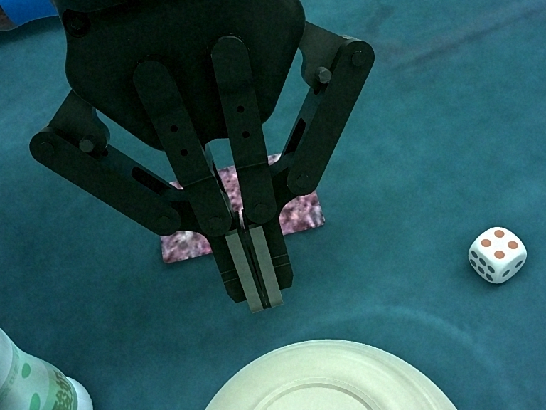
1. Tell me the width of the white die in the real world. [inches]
Roughly 0.9 in
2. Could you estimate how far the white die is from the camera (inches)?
Roughly 9.9 in
